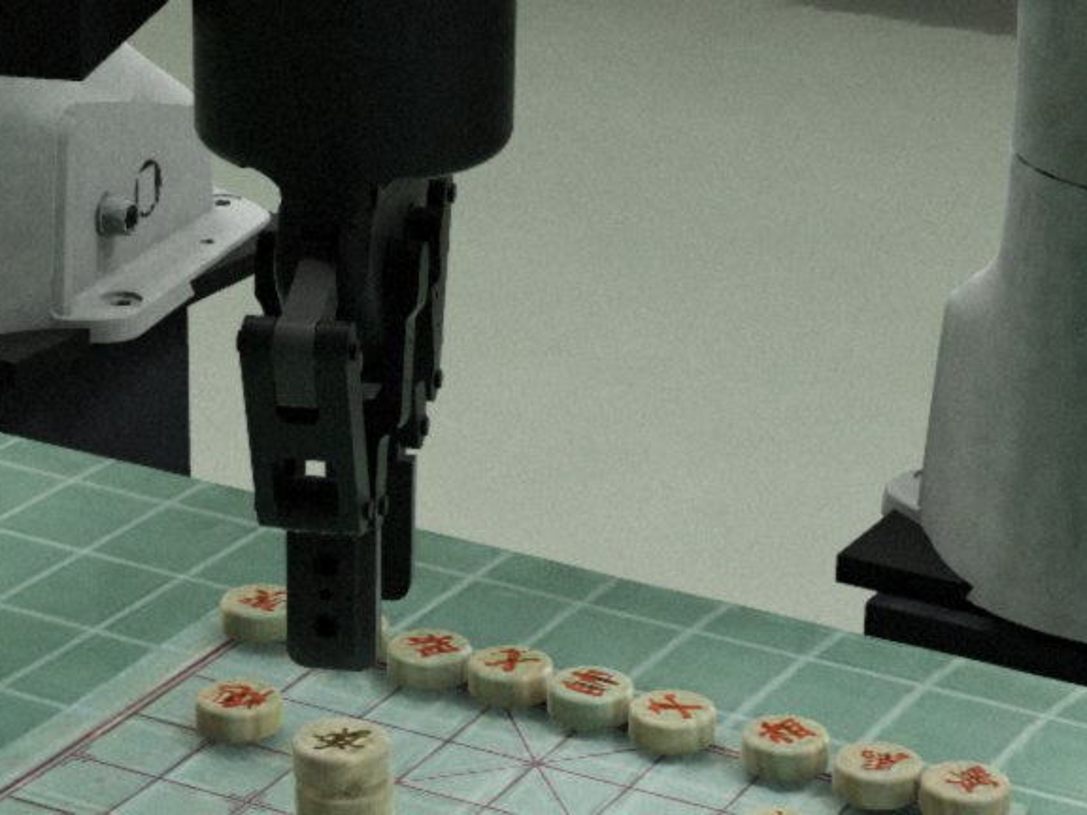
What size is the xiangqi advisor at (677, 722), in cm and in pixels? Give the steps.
Actual size ≈ 2.5 cm
Edge pixels: (628, 722), (714, 722)
Size in the image = 714 − 628 = 86 px
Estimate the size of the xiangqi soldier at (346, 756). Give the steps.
Actual size ≈ 2.5 cm
Edge pixels: (292, 756), (390, 756)
Size in the image = 390 − 292 = 98 px
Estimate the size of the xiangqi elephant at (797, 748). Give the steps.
Actual size ≈ 2.5 cm
Edge pixels: (740, 748), (830, 748)
Size in the image = 830 − 740 = 90 px
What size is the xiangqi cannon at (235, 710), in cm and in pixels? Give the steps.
Actual size ≈ 2.5 cm
Edge pixels: (194, 710), (283, 710)
Size in the image = 283 − 194 = 89 px
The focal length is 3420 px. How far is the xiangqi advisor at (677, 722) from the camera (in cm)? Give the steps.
Distance from the camera = focal length × actual size ÷ size in the image = 3420 × 2.5 ÷ 86 = 99.4 cm
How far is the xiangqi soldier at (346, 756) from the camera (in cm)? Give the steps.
Distance from the camera = focal length × actual size ÷ size in the image = 3420 × 2.5 ÷ 98 = 87.2 cm
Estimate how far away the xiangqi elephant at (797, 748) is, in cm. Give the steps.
Distance from the camera = focal length × actual size ÷ size in the image = 3420 × 2.5 ÷ 90 = 95.0 cm
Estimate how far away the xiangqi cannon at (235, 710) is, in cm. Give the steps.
Distance from the camera = focal length × actual size ÷ size in the image = 3420 × 2.5 ÷ 89 = 96.1 cm
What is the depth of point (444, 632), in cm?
102.5
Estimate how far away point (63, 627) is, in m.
1.05
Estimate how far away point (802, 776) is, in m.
0.96
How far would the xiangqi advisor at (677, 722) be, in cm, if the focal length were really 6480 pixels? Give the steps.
Distance from the camera = focal length × actual size ÷ size in the image = 6480 × 2.5 ÷ 86 = 188.4 cm
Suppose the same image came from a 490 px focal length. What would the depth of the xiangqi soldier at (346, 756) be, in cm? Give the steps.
Distance from the camera = focal length × actual size ÷ size in the image = 490 × 2.5 ÷ 98 = 12.5 cm
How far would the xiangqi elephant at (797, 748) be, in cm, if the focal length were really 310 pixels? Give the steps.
Distance from the camera = focal length × actual size ÷ size in the image = 310 × 2.5 ÷ 90 = 8.6 cm
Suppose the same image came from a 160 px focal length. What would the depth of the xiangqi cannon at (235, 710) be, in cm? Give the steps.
Distance from the camera = focal length × actual size ÷ size in the image = 160 × 2.5 ÷ 89 = 4.5 cm
